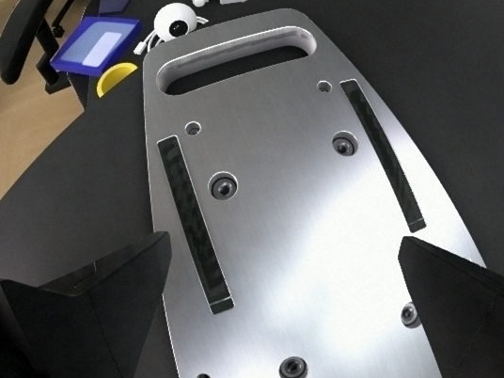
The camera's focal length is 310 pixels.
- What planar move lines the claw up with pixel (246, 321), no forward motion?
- Slide 0.7 inches left and 2.0 inches down.
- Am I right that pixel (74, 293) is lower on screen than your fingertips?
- Yes.
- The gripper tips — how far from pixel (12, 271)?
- Around 7.7 inches, I'd say.
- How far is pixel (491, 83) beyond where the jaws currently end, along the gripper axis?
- 5.3 inches in the pointing direction.
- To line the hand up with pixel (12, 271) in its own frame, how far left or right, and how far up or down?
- Shift 7.3 inches left and 1.7 inches down.
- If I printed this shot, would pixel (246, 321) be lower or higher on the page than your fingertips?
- In the shot, pixel (246, 321) appears lower than the fingertips.
